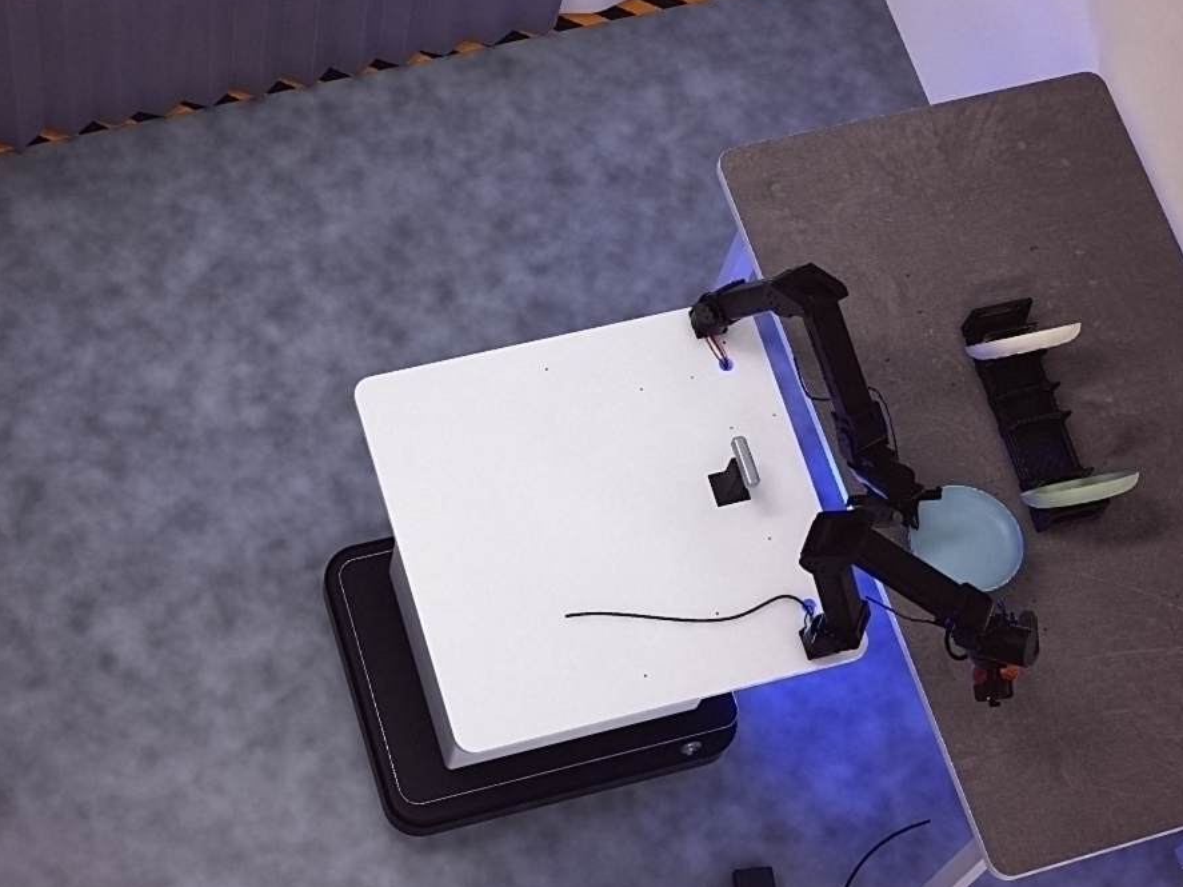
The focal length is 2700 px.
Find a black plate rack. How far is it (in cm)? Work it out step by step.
Pixel: (1030, 388)
Edges: (997, 429), (1058, 406)
Size in pixels = √((1058 − 997)² + (429 − 406)²) = 65 px
Actual size ≈ 11.7 cm
Depth = focal length × actual size ÷ size in pixels = 2700 × 11.7 ÷ 65 = 486.0 cm
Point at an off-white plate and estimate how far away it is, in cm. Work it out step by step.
Pixel: (1072, 330)
Edges: (971, 354), (1078, 331)
Size in pixels = √((1078 − 971)² + (354 − 331)²) = 109 px
Actual size ≈ 18.4 cm
Depth = focal length × actual size ÷ size in pixels = 2700 × 18.4 ÷ 109 = 455.8 cm
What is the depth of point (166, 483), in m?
5.298
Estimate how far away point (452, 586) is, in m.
4.463
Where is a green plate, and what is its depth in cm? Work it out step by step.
Pixel: (1080, 487)
Edges: (1024, 502), (1137, 479)
Size in pixels = √((1137 − 1024)² + (502 − 479)²) = 115 px
Actual size ≈ 18.8 cm
Depth = focal length × actual size ÷ size in pixels = 2700 × 18.8 ÷ 115 = 441.4 cm
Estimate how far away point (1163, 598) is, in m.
4.593
